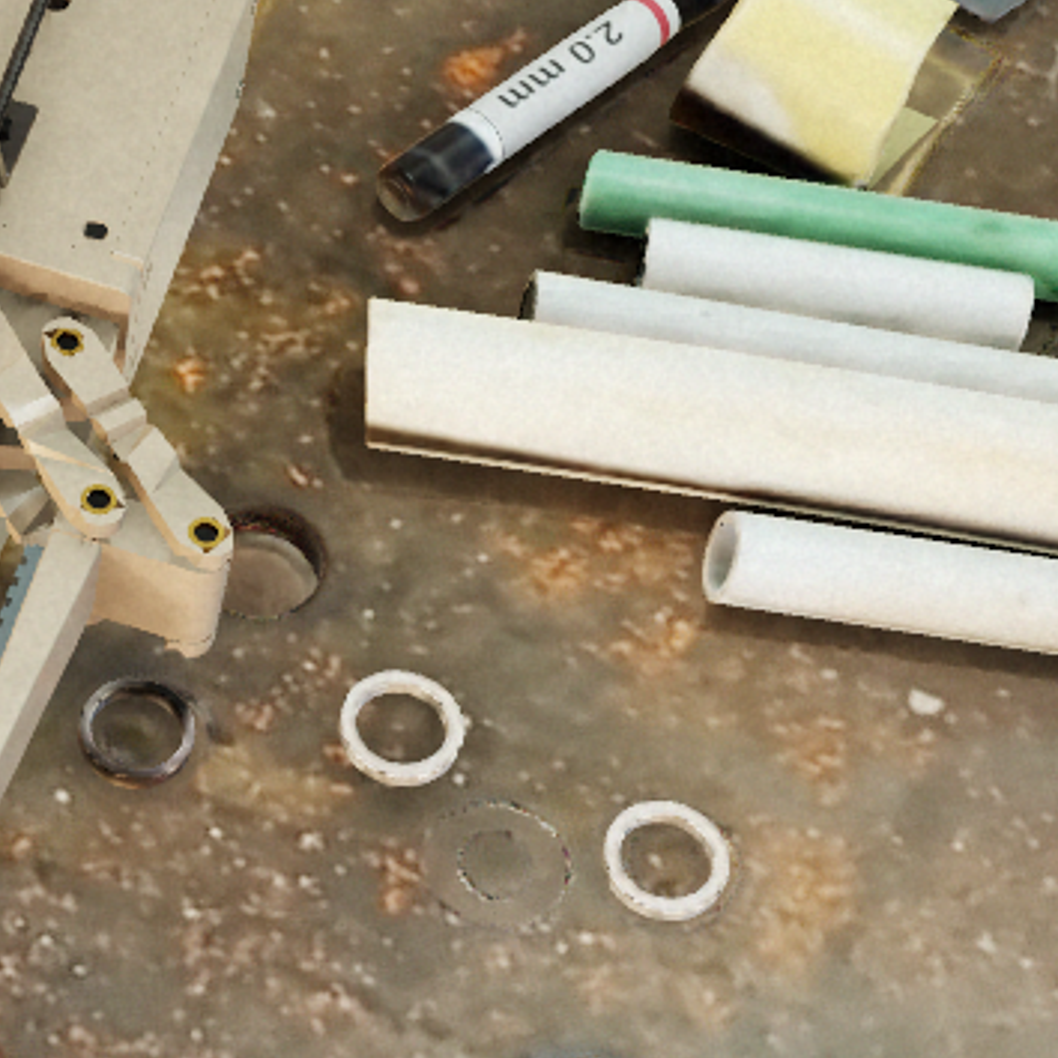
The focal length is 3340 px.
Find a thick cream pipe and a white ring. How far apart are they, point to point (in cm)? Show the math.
Thick cream pipe: pixel (563, 410), depth ≈ 74.4 cm
White ring: pixel (443, 709), depth ≈ 73.3 cm
Offset in the image plane ≈ 7.2 cm
Depth offset = 74.4 − 73.3 = 1.1 cm
Straight-line distance = √(offset in the image plane² + depth offset²) = √(7.2² + 1.1²) = 7.3 cm
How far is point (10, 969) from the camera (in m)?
0.699
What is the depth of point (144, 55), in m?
0.586
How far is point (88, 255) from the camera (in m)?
0.563
